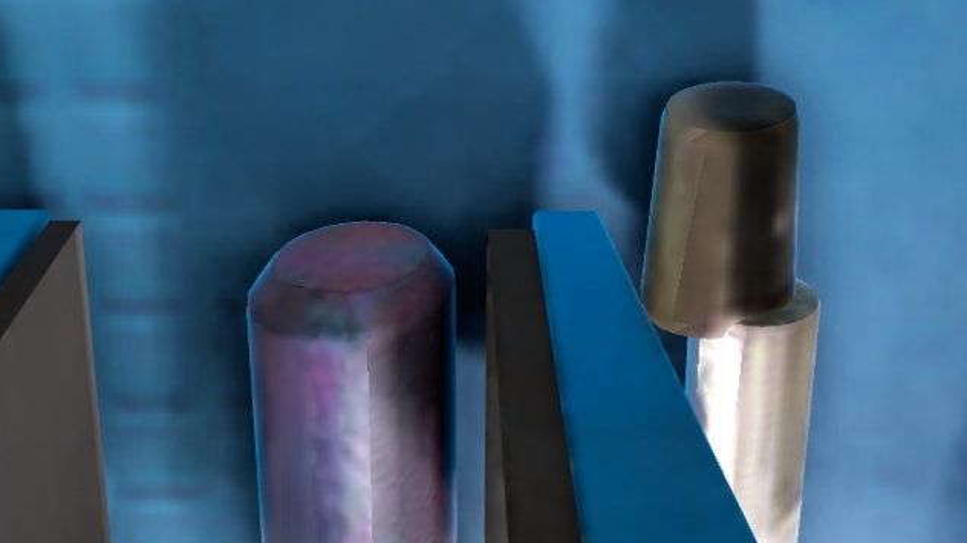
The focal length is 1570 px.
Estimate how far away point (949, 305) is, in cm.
11.0
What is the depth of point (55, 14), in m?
0.10
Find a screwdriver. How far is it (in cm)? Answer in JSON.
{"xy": [340, 392], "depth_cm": 9.6}
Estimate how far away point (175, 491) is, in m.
0.12
